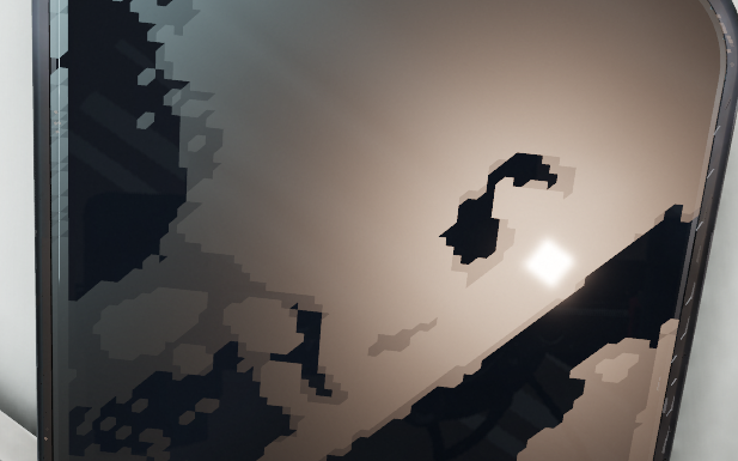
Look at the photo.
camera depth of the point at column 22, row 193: 0.153 metres
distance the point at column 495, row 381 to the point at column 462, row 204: 0.023 metres
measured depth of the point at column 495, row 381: 0.126 metres
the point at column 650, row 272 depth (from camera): 0.121 metres
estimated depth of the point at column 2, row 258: 0.158 metres
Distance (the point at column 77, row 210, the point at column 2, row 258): 0.039 metres
